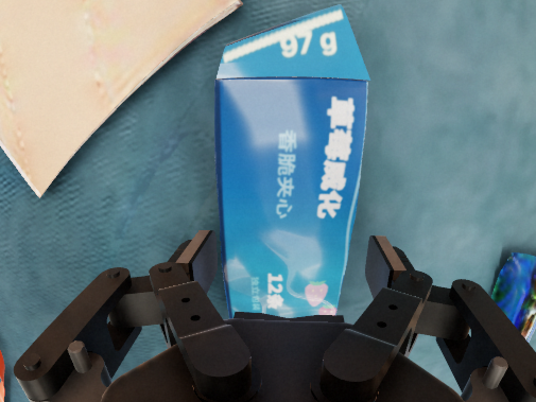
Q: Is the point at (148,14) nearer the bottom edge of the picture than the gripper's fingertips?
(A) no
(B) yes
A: (A) no
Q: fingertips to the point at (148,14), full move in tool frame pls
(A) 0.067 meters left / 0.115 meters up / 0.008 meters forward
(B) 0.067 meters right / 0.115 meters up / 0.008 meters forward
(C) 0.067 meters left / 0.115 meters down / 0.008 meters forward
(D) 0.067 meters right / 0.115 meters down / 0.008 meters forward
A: (A) 0.067 meters left / 0.115 meters up / 0.008 meters forward
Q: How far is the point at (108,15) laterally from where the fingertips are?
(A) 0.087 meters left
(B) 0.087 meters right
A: (A) 0.087 meters left
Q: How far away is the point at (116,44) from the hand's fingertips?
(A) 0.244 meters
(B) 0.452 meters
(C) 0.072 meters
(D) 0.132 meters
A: (D) 0.132 meters
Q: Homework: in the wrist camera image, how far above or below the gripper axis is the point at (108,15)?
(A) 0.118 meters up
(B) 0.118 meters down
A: (A) 0.118 meters up
